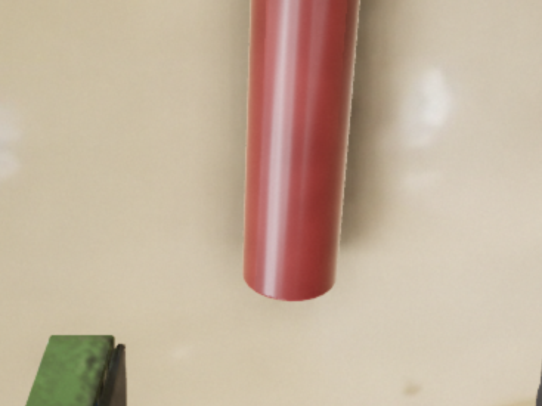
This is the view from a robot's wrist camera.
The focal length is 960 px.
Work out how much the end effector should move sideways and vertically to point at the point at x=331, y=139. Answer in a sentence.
3 mm right and 9 mm up should do it.

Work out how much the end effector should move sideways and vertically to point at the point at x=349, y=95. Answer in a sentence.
6 mm right and 15 mm up should do it.

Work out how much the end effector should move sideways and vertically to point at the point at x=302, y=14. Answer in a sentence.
2 mm left and 30 mm up should do it.

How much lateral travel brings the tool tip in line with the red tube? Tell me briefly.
3 mm left, roughly.

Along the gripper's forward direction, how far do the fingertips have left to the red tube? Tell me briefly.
About 56 mm, forward only.

